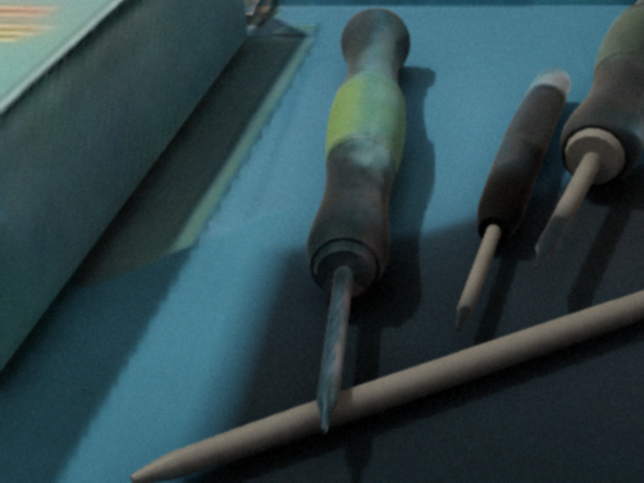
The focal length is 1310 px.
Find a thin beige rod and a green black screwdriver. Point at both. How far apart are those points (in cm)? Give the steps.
Thin beige rod: pixel (566, 332), depth ≈ 18.4 cm
Green black screwdriver: pixel (373, 85), depth ≈ 24.1 cm
Offset in the image plane ≈ 4.8 cm
Depth offset = 24.1 − 18.4 = 5.7 cm
Straight-line distance = √(offset in the image plane² + depth offset²) = √(4.8² + 5.7²) = 7.5 cm
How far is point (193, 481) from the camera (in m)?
0.16
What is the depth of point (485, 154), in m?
0.25
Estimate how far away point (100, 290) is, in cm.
20.6
